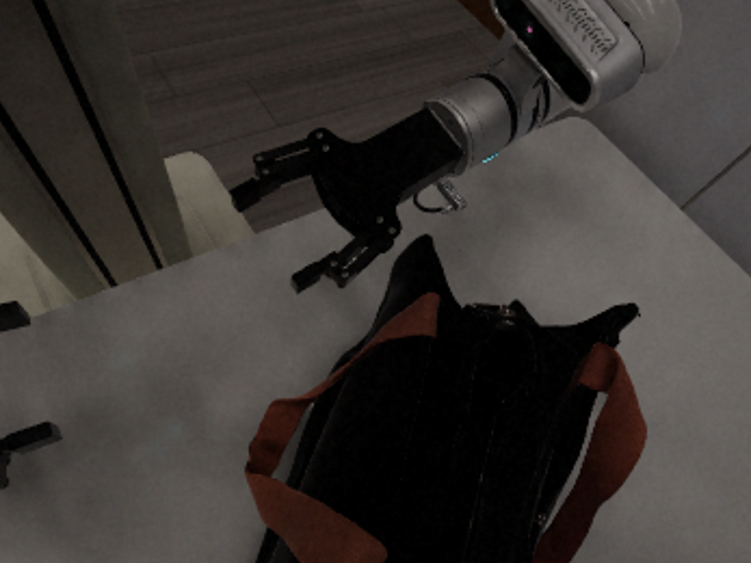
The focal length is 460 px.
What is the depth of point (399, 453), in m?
0.21
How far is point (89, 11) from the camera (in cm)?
44.2
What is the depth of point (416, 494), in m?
0.20
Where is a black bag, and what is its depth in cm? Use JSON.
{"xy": [449, 367], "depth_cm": 23.2}
